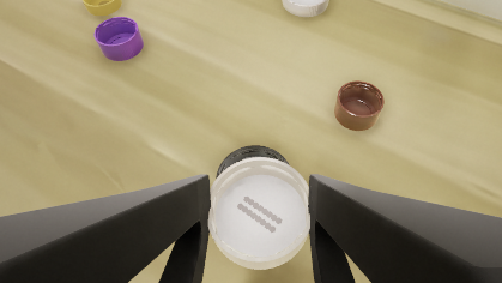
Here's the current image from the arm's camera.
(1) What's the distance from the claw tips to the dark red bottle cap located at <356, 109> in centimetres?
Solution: Roughly 15.7cm
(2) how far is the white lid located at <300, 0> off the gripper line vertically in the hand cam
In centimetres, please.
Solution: Up by 5.4cm
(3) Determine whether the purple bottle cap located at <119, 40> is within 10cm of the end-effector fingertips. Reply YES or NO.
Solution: NO
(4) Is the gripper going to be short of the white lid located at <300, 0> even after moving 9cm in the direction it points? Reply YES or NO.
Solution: YES
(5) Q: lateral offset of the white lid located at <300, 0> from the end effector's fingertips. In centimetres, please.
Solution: Right by 3.0cm
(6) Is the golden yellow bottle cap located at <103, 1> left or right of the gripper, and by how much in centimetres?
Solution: Left by 13.9cm
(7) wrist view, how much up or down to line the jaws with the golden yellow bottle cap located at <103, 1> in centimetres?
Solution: Up by 5.3cm
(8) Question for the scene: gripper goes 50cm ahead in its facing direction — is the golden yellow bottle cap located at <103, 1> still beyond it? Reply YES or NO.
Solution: NO
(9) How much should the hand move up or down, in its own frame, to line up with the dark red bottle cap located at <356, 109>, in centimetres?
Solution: Down by 1.6cm
